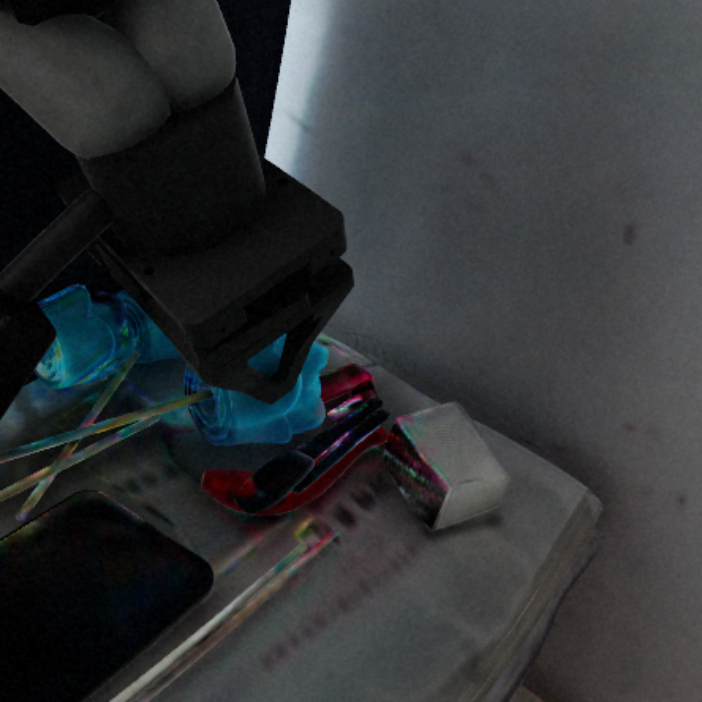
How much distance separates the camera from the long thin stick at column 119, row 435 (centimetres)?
Roughly 30.8 cm from the viewpoint.
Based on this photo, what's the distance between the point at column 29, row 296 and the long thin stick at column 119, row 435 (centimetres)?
About 11.2 cm.
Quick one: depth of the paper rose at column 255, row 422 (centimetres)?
About 31.7 cm.
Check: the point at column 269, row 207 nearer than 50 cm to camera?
yes
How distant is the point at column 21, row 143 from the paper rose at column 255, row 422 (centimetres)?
Best guess: 19.7 cm.
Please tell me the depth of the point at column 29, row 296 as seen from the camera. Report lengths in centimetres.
Maybe 21.2 cm.
